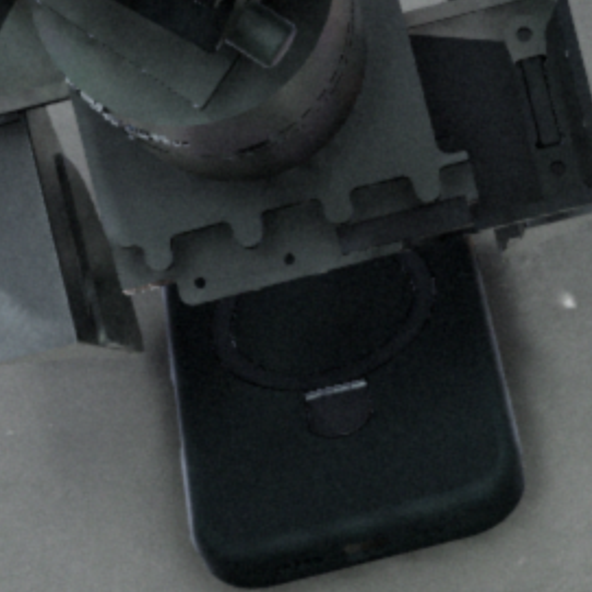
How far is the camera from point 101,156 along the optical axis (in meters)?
0.71

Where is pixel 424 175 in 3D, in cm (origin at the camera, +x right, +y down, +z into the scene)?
(2.8, -2.6, 70.4)

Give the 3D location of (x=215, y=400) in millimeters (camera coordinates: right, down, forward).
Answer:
(-19, 25, 774)

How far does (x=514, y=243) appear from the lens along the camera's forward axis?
0.75 metres

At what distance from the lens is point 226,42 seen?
600mm

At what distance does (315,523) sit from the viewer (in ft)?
2.41

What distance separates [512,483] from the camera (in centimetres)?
73.5

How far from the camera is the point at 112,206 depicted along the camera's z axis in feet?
2.32

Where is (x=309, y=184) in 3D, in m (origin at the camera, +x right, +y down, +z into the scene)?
(0.003, -0.024, 0.705)

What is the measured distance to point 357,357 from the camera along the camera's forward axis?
77.3cm

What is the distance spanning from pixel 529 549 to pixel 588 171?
0.09 metres

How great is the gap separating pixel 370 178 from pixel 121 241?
0.181 feet

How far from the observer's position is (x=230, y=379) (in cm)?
77.8

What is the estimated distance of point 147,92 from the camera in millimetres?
605
